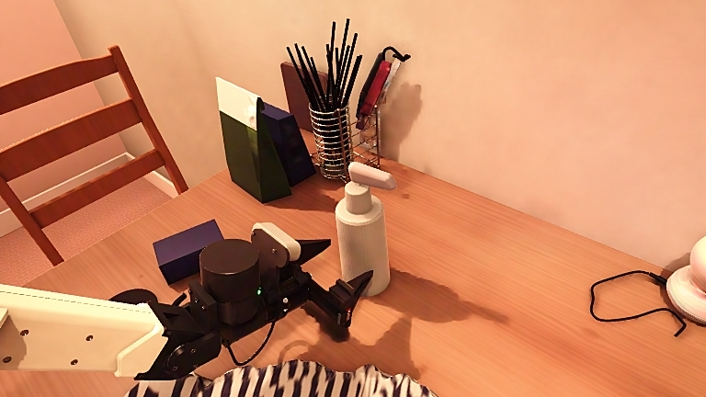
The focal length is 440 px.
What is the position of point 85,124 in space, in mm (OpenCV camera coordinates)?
(-696, -192, 1133)

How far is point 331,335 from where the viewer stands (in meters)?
0.593

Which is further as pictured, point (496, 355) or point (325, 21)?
point (325, 21)

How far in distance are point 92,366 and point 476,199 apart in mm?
625

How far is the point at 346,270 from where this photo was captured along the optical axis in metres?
0.623

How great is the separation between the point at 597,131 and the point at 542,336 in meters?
0.287

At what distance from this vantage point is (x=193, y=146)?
163.7 cm

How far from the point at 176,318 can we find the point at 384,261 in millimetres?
283

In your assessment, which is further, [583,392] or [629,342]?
[629,342]

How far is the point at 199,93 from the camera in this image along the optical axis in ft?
4.495

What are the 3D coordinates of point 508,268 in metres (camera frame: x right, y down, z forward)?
(0.235, 0.106, 0.658)

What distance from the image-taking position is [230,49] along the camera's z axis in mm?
1116

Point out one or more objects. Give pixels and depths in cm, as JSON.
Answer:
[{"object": "small dark blue box", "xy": [171, 257], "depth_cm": 67.6}, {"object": "red packet", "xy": [370, 91], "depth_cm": 81.7}, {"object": "chair", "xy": [11, 166], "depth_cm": 104.3}]

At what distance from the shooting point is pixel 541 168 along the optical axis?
0.686 m

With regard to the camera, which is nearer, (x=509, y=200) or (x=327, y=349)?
(x=327, y=349)

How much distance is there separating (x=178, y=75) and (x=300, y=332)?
3.617 feet

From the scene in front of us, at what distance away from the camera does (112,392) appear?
55.6 centimetres

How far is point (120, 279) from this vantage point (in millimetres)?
710
